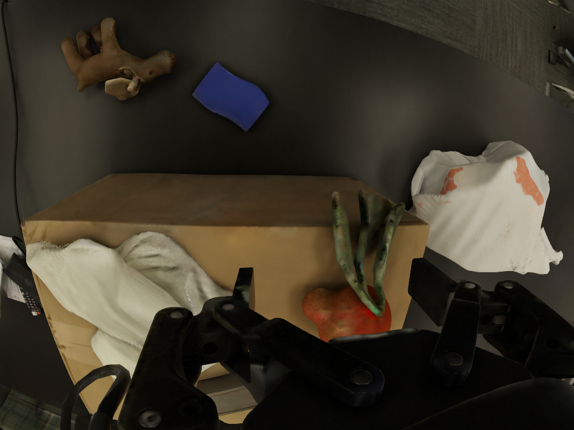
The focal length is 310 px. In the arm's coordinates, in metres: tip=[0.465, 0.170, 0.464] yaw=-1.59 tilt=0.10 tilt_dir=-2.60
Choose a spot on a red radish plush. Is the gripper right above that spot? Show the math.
Red radish plush: pixel (365, 304)
Going straight down, the gripper lands at: (273, 162)
Offset right in the image ≈ 0.058 m
Offset up in the image ≈ -0.082 m
Image right, in the arm's axes = (cos(yaw), sin(yaw)) = (cos(-1.59), sin(-1.59)) = (-0.019, -1.000)
Image up, in the arm's axes = (-sin(yaw), cos(yaw)) = (1.000, -0.019)
Move = offset right × image right + offset up × image up = 0.058 × (-0.019, -1.000) + (-0.082) × (1.000, -0.019) = (-0.083, -0.056) m
Goal = tip + move = (0.465, 0.170) + (-0.083, -0.056) = (0.382, 0.114) m
Distance to move = √((-0.083)² + (-0.056)²) = 0.100 m
Lined up (within 0.02 m)? 0.100 ≥ 0.02, so no
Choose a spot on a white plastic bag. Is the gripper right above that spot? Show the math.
White plastic bag: pixel (460, 206)
Going straight down, the gripper lands at: (273, 162)
Offset right in the image ≈ 0.289 m
Offset up in the image ≈ -0.050 m
Image right, in the arm's axes = (cos(yaw), sin(yaw)) = (cos(-1.59), sin(-1.59)) = (-0.019, -1.000)
Image up, in the arm's axes = (-sin(yaw), cos(yaw)) = (1.000, -0.019)
Move = offset right × image right + offset up × image up = 0.289 × (-0.019, -1.000) + (-0.050) × (1.000, -0.019) = (-0.055, -0.288) m
Goal = tip + move = (0.465, 0.170) + (-0.055, -0.288) = (0.410, -0.118) m
Distance to move = √((-0.055)² + (-0.288)²) = 0.293 m
Lined up (within 0.02 m)? 0.293 ≥ 0.02, so no
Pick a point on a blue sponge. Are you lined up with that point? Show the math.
Blue sponge: pixel (237, 98)
Going straight down, the gripper lands at: (273, 162)
Offset right in the image ≈ -0.060 m
Offset up in the image ≈ 0.113 m
Image right, in the arm's axes = (cos(yaw), sin(yaw)) = (cos(-1.59), sin(-1.59)) = (-0.019, -1.000)
Image up, in the arm's axes = (-sin(yaw), cos(yaw)) = (1.000, -0.019)
Move = offset right × image right + offset up × image up = -0.060 × (-0.019, -1.000) + 0.113 × (1.000, -0.019) = (0.114, 0.058) m
Goal = tip + move = (0.465, 0.170) + (0.114, 0.058) = (0.579, 0.228) m
Distance to move = √(0.114² + 0.058²) = 0.128 m
Lined up (within 0.02 m)? 0.128 ≥ 0.02, so no
